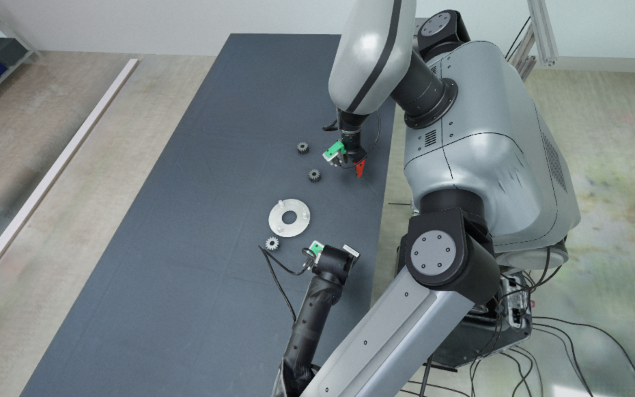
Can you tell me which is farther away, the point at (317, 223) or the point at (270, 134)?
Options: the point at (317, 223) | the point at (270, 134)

the point at (270, 134)

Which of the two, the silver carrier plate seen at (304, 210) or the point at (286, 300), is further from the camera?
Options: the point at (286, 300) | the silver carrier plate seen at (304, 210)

the silver carrier plate seen at (304, 210)

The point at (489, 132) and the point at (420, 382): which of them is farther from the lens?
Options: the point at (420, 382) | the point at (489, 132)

the point at (420, 382)

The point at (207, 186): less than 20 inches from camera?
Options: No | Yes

No

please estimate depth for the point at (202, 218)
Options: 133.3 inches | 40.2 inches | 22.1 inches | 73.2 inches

40.2 inches

